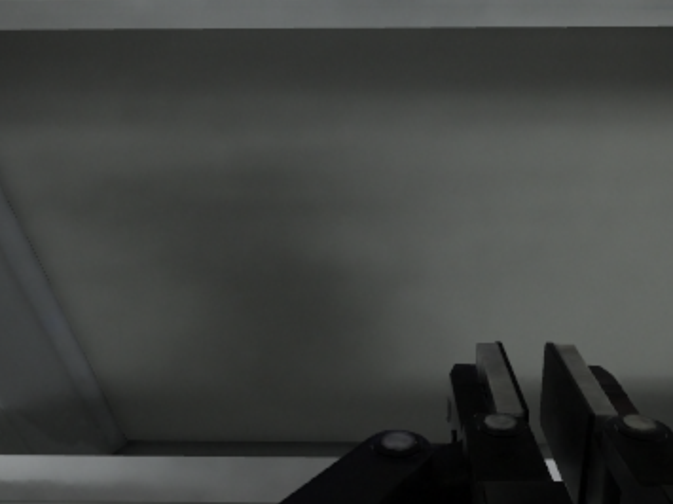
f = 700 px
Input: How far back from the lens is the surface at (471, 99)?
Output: 34.8cm
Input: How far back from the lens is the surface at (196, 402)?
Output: 55.1cm
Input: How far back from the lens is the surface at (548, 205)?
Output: 39.1cm
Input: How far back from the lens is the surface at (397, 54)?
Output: 33.4cm
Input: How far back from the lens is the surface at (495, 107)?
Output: 35.0cm
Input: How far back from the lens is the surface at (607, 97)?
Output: 34.1cm
